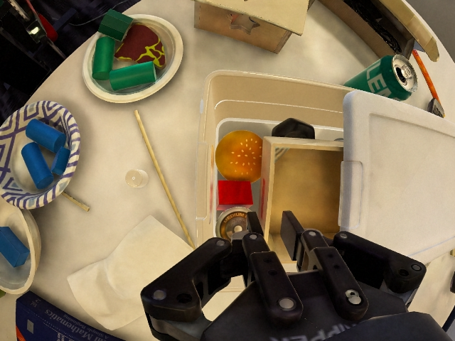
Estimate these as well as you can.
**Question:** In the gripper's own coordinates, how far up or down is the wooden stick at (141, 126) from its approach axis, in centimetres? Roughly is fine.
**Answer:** Up by 7 cm

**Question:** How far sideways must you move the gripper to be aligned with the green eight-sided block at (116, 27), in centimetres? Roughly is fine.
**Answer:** Left by 18 cm

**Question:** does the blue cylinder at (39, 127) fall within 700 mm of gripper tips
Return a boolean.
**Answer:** True

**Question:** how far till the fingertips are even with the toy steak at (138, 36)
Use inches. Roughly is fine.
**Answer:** Approximately 6 in

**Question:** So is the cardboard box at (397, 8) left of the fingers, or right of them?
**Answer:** Right

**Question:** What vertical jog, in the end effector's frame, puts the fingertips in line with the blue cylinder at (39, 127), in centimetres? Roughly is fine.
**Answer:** Up by 8 cm

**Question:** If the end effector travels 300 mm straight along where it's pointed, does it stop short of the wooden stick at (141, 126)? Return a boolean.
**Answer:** False

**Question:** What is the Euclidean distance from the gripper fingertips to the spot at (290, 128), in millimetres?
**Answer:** Approximately 136 mm

